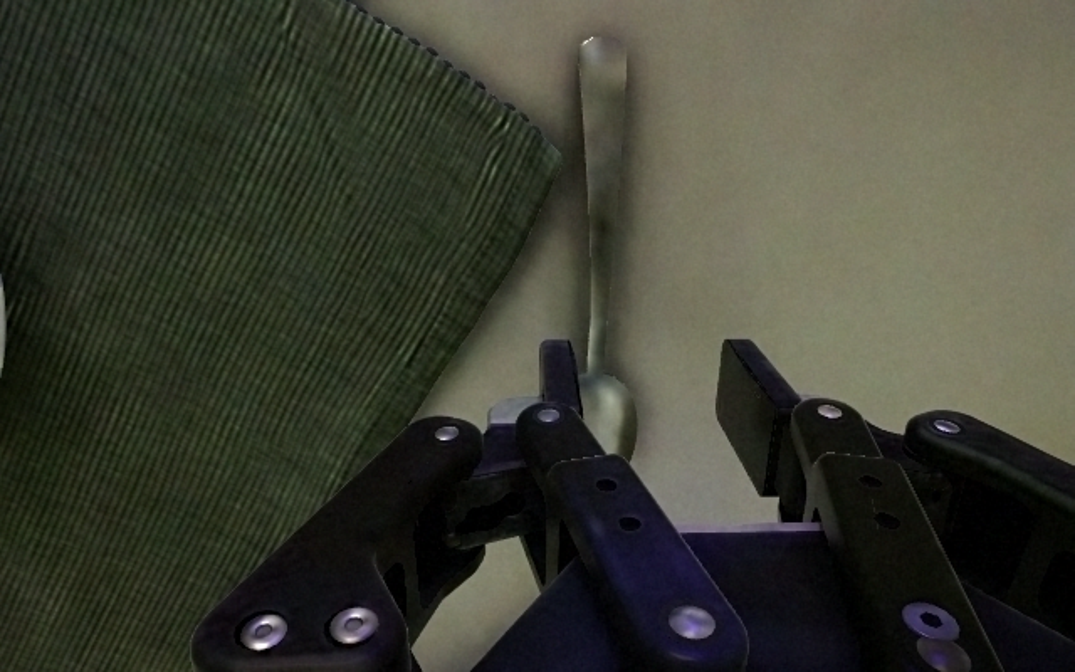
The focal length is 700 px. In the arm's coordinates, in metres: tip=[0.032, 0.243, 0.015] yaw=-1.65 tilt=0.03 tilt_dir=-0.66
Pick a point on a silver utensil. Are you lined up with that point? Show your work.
Silver utensil: pixel (600, 84)
Going straight down, the gripper lands at: (609, 302)
Gap right in the image ≈ -0.004 m
Gap up in the image ≈ 0.068 m
Image right, in the arm's axes = (cos(yaw), sin(yaw)) = (cos(-1.65), sin(-1.65)) = (-0.079, -0.997)
Image up, in the arm's axes = (-sin(yaw), cos(yaw)) = (0.997, -0.079)
Move = gap right · image right + gap up · image up = -0.004 · (-0.079, -0.997) + 0.068 · (0.997, -0.079) = (0.068, -0.001) m
Target = tip + move = (0.032, 0.243) + (0.068, -0.001) = (0.100, 0.242) m
Distance to move = √(0.068² + (-0.001)²) = 0.068 m
Lined up (within 0.02 m)? 0.068 ≥ 0.02, so no
